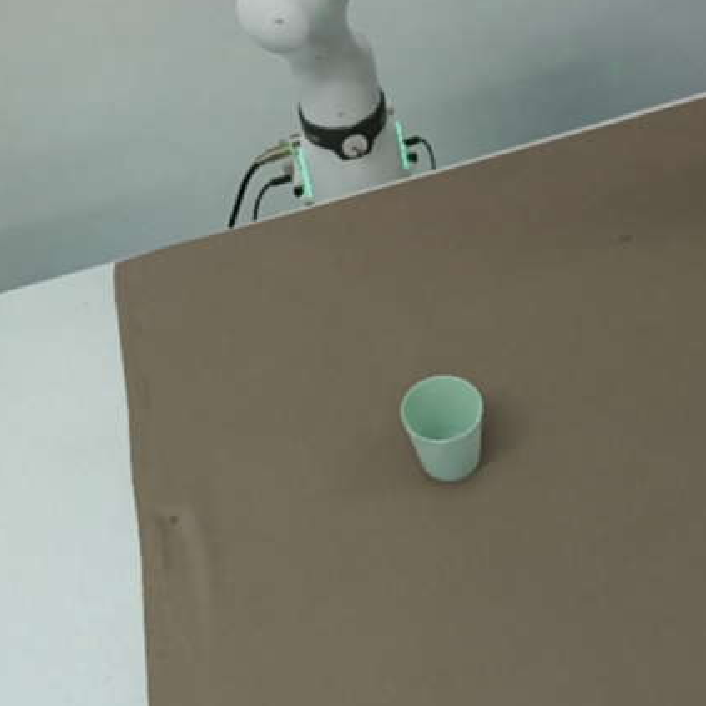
How far off is the green cup at x=438, y=406 from whoever took this picture, in mm? Use a full sentence.
The range from the camera to the green cup at x=438, y=406 is 884 millimeters.
Tell me the distance between the camera and pixel x=216, y=628. (Unit: mm) Use a full sentence.
Relative to the camera, pixel x=216, y=628 sits at a depth of 822 millimeters.
Depth to pixel x=428, y=591, please. (Unit: mm) Use a full sentence.
The camera sees pixel x=428, y=591 at a depth of 813 millimeters.
Which of pixel x=424, y=591 or pixel x=483, y=289 is the shorter distance from the camera? Use a full sentence.
Of pixel x=483, y=289 and pixel x=424, y=591, the one nearer the lens is pixel x=424, y=591.
Estimate how far from the lens pixel x=142, y=426 is. (Unit: mm) Use a full sentence.
The distance between the camera and pixel x=142, y=426 comes out to 988 millimeters.
What's the depth to pixel x=458, y=439, in mm? Use a full sentence.
Pixel x=458, y=439 appears at a camera distance of 810 millimeters.
How far back from the lens is pixel x=568, y=630, in mm? Use a full sentence.
Pixel x=568, y=630 appears at a camera distance of 771 millimeters.
